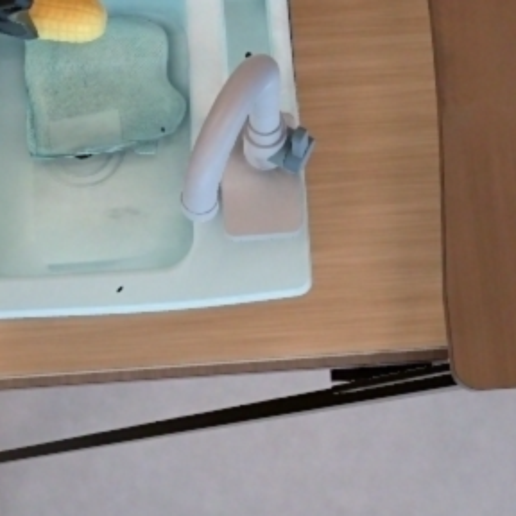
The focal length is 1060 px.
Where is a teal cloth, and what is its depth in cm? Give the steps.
Pixel: (138, 101)
Endpoints: (27, 90), (169, 82)
Span in the image = √((169 − 27)² + (90 − 82)²) = 142 px
Actual span ≈ 10.3 cm
Depth = focal length × actual span / span in the image = 1060 × 10.3 / 142 = 76.9 cm
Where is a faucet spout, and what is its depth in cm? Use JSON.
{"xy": [258, 83], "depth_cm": 52.5}
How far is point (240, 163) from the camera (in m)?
0.69
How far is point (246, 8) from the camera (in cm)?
76.5
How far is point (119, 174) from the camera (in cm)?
76.1
